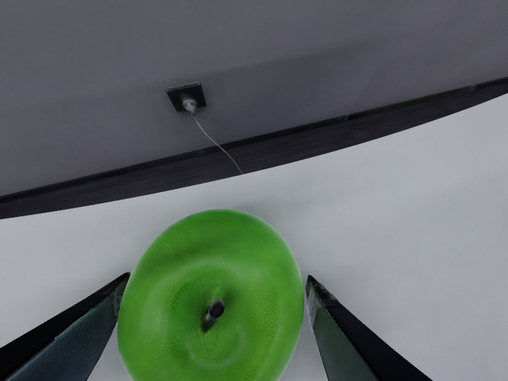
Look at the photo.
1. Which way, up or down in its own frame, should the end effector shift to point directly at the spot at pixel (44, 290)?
Move down.
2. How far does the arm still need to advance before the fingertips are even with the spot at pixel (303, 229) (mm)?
Still 44mm.
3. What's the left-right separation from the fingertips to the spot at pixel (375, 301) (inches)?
Estimate: 4.0in right.
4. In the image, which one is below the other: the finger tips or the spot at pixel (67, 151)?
The finger tips appear below the spot at pixel (67, 151) in the image.
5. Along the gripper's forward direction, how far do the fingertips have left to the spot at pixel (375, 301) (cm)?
1.8cm in the pointing direction.
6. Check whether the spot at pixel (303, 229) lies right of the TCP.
yes
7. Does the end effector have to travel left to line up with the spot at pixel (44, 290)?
yes
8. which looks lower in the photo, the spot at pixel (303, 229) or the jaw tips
In the photo, the jaw tips appear lower than the spot at pixel (303, 229).
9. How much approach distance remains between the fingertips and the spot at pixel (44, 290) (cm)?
Around 2.1cm to go.
